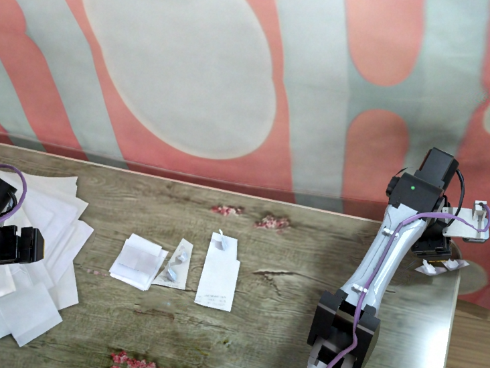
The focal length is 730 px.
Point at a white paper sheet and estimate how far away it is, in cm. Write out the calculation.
Location: (213, 291)
Opposite edges: (212, 307), (230, 237)
Apparent size = √((230 - 212)² + (307 - 237)²) = 72 px
Actual size ≈ 14.8 cm
Distance from the camera = focal length · actual size / apparent size = 730 · 14.8 / 72 = 150.1 cm
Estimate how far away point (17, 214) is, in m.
1.55
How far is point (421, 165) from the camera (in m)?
1.23
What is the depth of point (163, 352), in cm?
141.4
